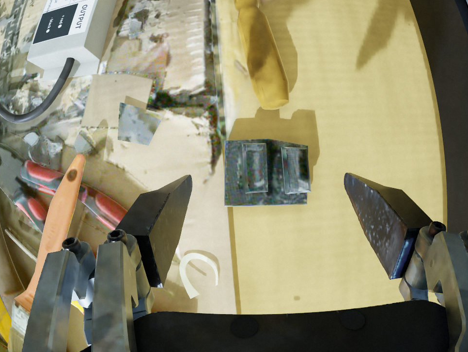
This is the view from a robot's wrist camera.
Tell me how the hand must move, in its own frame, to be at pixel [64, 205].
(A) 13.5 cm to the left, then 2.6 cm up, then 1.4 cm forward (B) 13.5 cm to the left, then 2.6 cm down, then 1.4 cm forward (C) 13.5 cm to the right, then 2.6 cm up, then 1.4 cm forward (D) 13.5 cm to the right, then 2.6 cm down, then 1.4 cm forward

(B)

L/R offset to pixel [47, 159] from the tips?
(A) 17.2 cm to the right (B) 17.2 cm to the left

(B)

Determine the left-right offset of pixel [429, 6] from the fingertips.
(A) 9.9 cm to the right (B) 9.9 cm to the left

(A)

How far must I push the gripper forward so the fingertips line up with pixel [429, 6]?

2.9 cm

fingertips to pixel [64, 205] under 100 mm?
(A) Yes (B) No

(B)

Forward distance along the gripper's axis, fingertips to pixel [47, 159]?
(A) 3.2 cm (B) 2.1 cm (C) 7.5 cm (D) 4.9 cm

(D)

